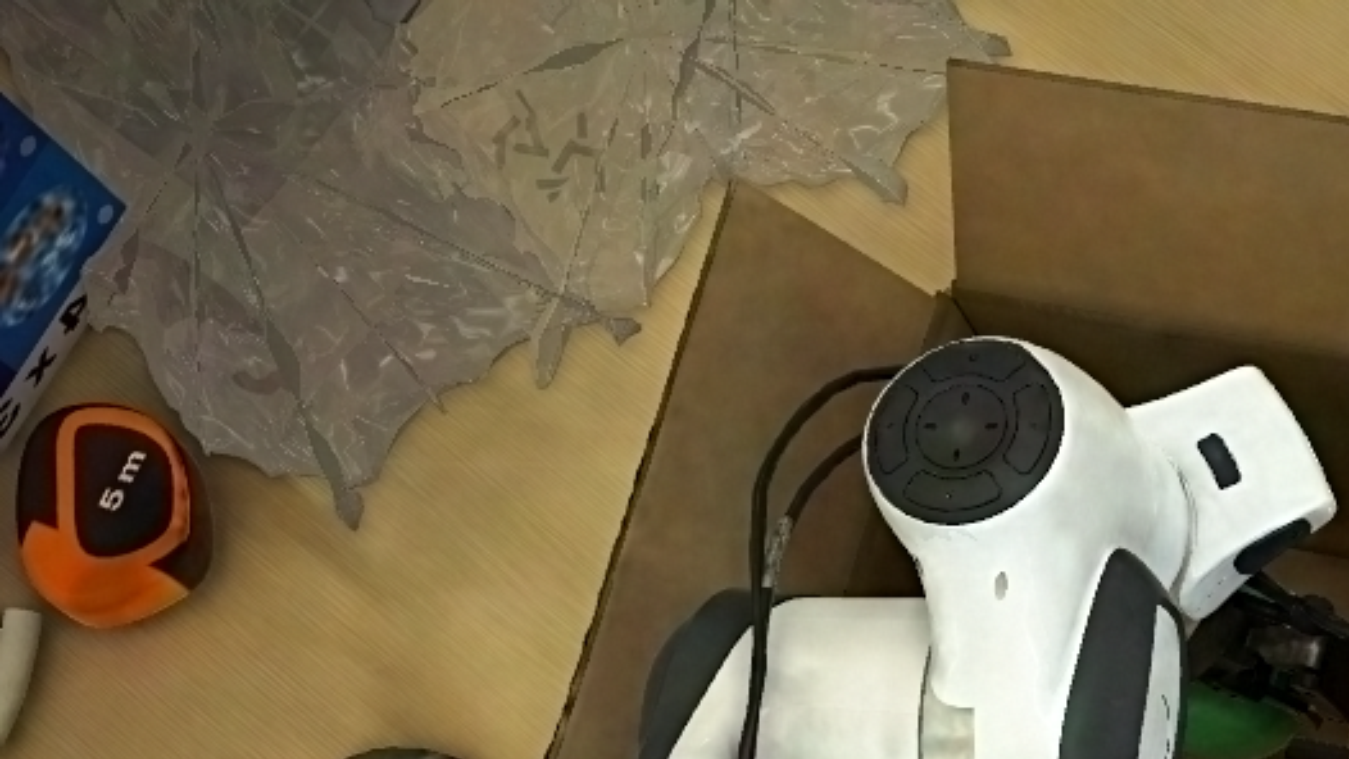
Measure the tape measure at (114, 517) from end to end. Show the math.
Actual size ≈ 10.1 cm
Edges: (100, 403), (127, 622)
Apparent size = √((127 - 100)² + (622 - 403)²) = 221 px
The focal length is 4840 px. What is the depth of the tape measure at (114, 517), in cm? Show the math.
Depth = focal length · actual size / apparent size = 4840 · 10.1 / 221 = 221.2 cm
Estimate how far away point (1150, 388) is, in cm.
190.7
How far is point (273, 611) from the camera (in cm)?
218.5
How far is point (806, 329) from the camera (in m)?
1.816
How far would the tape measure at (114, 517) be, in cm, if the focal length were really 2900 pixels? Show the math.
Depth = focal length · actual size / apparent size = 2900 · 10.1 / 221 = 132.5 cm
